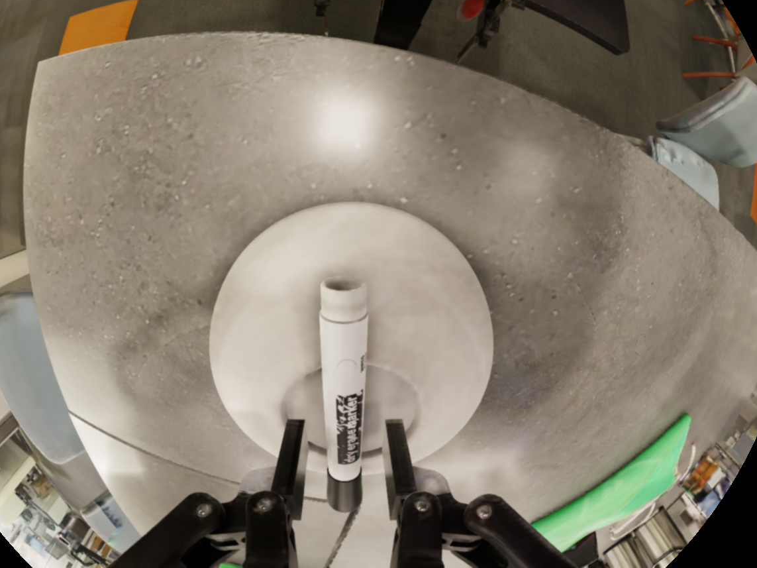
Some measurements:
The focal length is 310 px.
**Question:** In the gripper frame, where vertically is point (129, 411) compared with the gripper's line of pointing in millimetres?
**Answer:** down 100 mm

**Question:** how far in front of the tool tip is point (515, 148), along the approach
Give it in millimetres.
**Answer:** 75 mm

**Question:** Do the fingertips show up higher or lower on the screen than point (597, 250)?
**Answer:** lower

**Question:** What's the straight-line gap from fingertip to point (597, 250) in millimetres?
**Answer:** 204 mm

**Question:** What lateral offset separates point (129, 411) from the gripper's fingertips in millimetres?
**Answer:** left 209 mm

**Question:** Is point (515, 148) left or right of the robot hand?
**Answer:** right

